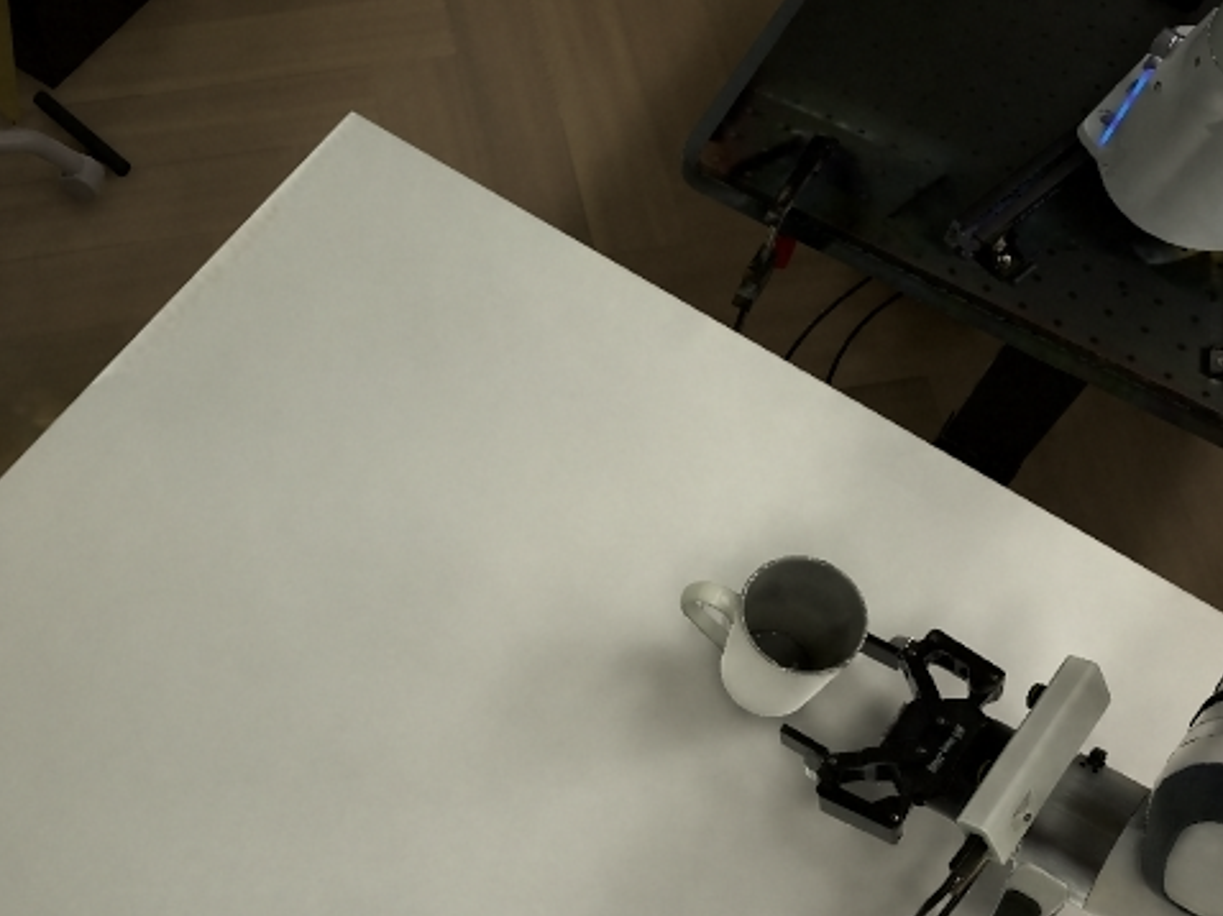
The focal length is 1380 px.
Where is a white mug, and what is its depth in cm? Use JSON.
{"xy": [784, 648], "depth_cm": 102.7}
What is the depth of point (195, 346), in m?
1.16
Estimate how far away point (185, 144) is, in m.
2.16
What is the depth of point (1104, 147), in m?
1.08
